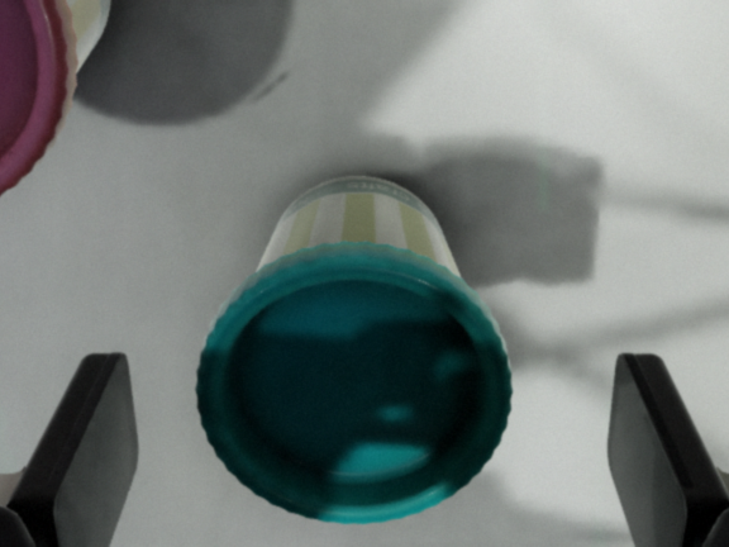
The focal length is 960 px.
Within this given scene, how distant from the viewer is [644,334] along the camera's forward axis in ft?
0.697

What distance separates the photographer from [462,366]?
0.521ft

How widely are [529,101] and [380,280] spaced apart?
0.213ft

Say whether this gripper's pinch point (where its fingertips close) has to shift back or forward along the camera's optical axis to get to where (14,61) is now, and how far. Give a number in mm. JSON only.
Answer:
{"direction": "back", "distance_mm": 25}

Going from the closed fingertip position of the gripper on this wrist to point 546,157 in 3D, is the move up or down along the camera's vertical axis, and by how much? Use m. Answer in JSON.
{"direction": "up", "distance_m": 0.041}

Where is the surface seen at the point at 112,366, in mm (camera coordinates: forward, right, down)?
(144, -38, 14)

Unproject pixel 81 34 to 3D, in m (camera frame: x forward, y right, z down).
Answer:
(0.153, -0.045, -0.038)

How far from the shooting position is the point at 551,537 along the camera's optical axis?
0.238m

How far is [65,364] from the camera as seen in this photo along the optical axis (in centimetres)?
21.7

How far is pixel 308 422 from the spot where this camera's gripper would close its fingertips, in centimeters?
1.4

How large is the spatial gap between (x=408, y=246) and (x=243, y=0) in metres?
0.059

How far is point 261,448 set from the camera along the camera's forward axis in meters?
0.165

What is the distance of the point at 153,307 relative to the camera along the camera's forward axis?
0.690 feet

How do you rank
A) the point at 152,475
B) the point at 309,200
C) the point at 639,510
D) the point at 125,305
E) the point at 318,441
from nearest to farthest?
the point at 639,510 < the point at 318,441 < the point at 309,200 < the point at 125,305 < the point at 152,475

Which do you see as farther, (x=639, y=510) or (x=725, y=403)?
(x=725, y=403)

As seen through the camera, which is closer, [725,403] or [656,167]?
[656,167]

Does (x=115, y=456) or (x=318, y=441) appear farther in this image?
(x=318, y=441)

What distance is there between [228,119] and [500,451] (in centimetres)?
10.0

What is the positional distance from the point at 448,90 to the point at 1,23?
0.086 meters

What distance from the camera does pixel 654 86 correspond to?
0.188m

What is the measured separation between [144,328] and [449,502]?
84mm

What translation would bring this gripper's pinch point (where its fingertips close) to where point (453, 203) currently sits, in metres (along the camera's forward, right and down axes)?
(0.037, 0.017, -0.032)

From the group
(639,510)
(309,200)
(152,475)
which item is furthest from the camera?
(152,475)

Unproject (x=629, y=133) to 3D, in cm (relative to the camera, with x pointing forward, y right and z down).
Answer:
(19.2, 5.3, -2.8)

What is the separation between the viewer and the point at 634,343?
0.701ft

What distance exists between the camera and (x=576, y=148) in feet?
0.636

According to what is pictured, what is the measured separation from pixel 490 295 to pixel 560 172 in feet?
0.102
